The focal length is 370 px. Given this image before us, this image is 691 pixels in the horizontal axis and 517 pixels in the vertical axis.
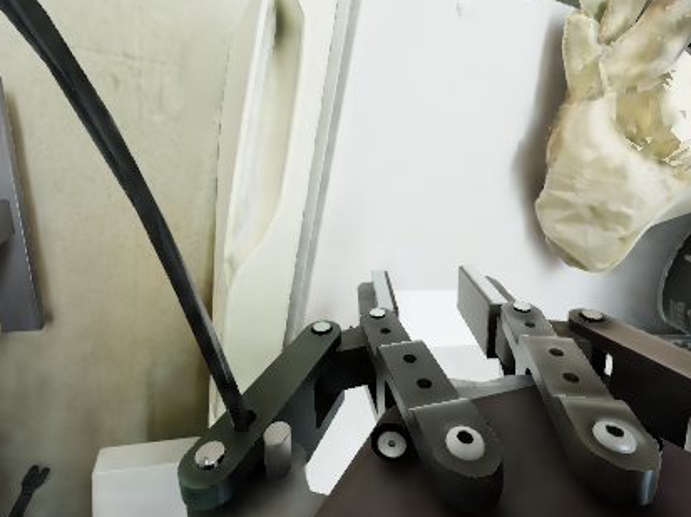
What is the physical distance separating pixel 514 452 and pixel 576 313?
62mm

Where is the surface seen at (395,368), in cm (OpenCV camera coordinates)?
(1.1, 2.4, 9.1)

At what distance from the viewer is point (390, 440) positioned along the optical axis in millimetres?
80

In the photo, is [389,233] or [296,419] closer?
[296,419]

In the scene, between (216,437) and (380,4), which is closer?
(216,437)

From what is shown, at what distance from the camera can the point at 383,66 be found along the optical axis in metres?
0.18

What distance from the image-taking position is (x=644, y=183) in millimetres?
194

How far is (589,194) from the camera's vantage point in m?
0.21

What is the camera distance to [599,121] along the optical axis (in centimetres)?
18.6

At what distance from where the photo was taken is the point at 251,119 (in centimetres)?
20.2

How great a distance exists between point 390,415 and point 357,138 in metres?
0.14

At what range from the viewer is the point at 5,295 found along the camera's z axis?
878mm

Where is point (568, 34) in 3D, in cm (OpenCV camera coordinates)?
(12.0, -12.3, 18.3)

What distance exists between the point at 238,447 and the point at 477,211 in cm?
20.8

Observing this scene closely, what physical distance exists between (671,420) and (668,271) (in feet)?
1.02

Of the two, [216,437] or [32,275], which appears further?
[32,275]

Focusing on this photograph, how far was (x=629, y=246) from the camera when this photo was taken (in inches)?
9.06

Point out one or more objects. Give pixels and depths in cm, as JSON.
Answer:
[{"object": "crumpled bag", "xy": [650, 138], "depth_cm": 18.5}]
